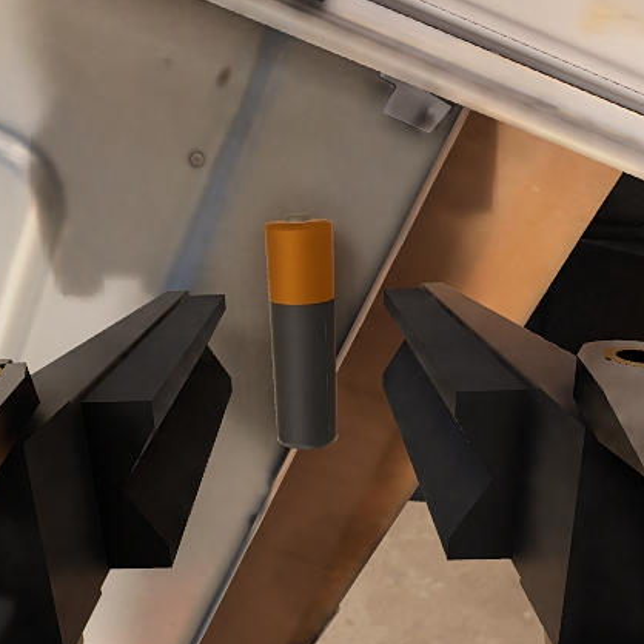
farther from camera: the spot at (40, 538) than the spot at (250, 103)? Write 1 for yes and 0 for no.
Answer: 0
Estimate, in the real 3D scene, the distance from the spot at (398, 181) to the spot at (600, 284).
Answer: Roughly 48.5 centimetres
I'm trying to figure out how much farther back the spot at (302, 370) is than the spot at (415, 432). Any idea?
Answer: Roughly 2.8 centimetres
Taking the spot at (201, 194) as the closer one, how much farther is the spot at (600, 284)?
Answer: Roughly 41.2 centimetres
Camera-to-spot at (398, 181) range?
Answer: Roughly 11.6 centimetres
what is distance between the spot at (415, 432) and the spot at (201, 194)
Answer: Roughly 7.0 centimetres
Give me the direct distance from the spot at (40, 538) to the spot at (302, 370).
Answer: Roughly 7.0 centimetres
